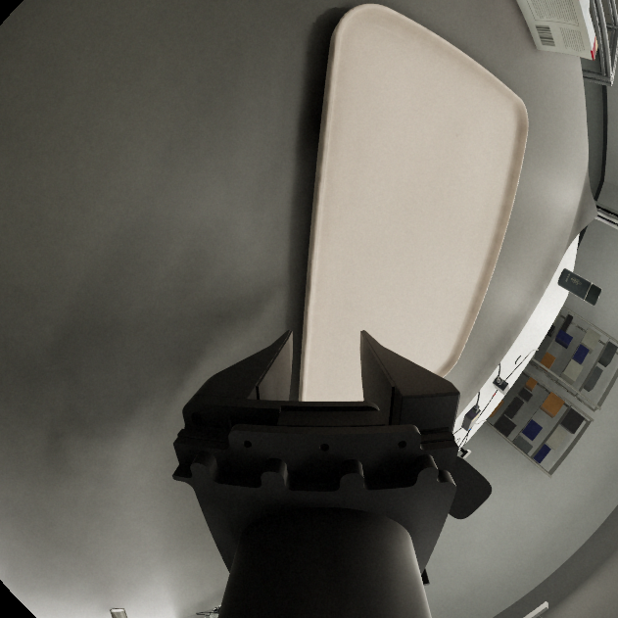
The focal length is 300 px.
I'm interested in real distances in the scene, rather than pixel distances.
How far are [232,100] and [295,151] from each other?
4.7cm

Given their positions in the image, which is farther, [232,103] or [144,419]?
[144,419]

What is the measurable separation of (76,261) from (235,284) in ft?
0.311

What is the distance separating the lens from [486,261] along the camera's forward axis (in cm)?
31.4

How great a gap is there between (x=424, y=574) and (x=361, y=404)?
91 mm

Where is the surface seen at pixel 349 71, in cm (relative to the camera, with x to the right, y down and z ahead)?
(2.1, -13.6, 13.0)

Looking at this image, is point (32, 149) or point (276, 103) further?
point (276, 103)

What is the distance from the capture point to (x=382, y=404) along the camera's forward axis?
0.346 ft

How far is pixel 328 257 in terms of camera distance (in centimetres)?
19.3

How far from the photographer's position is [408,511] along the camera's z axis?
0.219 ft

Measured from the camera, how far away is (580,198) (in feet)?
1.679

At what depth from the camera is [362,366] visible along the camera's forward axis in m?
0.149

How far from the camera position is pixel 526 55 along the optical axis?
186 mm

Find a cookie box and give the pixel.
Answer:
(542, 46)

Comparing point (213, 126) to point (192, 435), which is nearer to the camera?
point (192, 435)

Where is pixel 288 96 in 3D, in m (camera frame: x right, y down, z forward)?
(-0.013, -0.114, 0.130)

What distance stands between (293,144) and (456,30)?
18.6cm

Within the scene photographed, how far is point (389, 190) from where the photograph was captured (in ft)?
0.621
